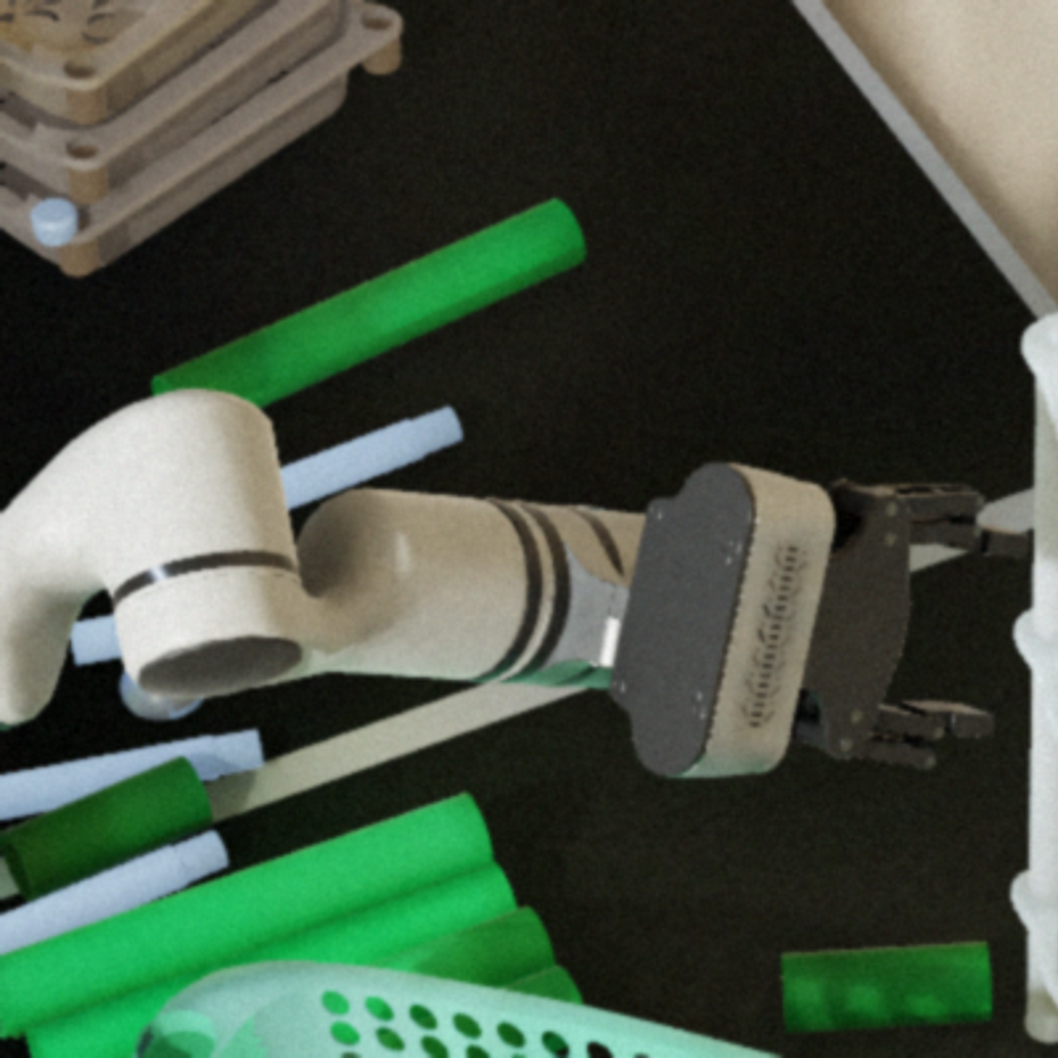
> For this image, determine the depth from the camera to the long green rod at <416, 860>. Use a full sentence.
Relative to the camera, the long green rod at <416, 860> sits at a depth of 2.42 m.
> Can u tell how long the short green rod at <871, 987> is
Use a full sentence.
At its longest, the short green rod at <871, 987> measures roughly 0.08 m.
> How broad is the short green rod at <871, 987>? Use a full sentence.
Edge to edge, the short green rod at <871, 987> spans 0.03 m.
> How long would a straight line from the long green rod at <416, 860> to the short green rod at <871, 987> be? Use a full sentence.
A straight line from the long green rod at <416, 860> to the short green rod at <871, 987> would be 0.18 m long.
